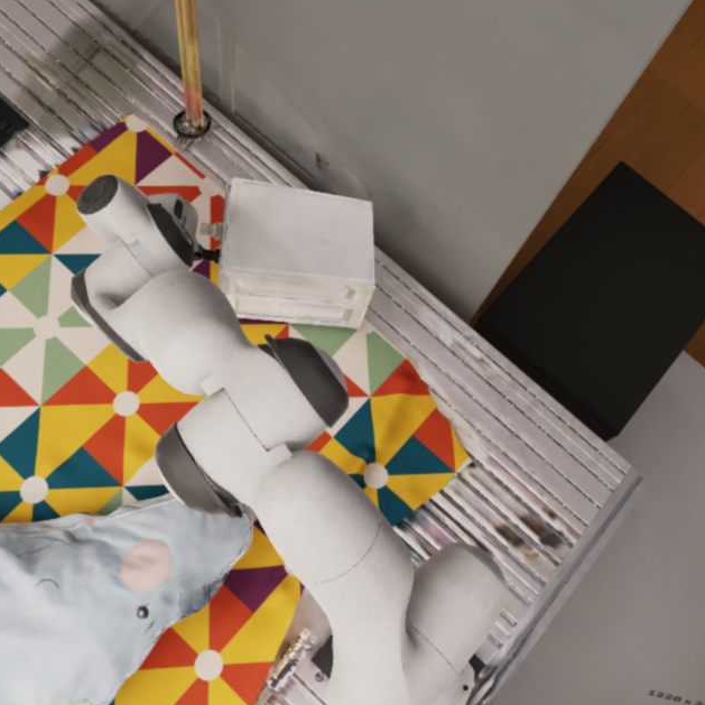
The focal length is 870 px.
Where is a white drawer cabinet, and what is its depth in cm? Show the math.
Location: (275, 251)
Opposite edges: (219, 245), (374, 260)
Size in the image = sqrt((374 - 219)^2 + (260 - 245)^2) = 156 px
True size ≈ 24.2 cm
Depth = focal length * true size / size in the image = 870 * 24.2 / 156 = 135.0 cm
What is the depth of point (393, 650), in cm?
91.4
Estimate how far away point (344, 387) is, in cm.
92.7
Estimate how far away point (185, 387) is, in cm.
91.6
